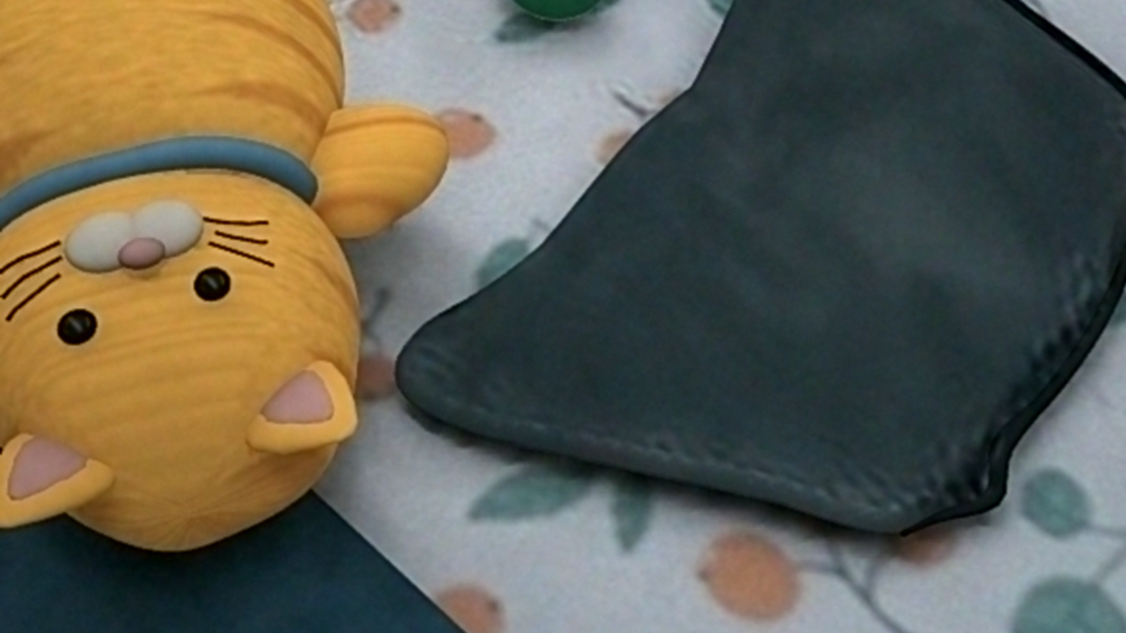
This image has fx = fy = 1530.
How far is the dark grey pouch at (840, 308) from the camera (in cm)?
49.8
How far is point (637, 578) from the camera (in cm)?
41.4
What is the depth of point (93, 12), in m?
0.408
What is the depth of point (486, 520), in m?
0.423
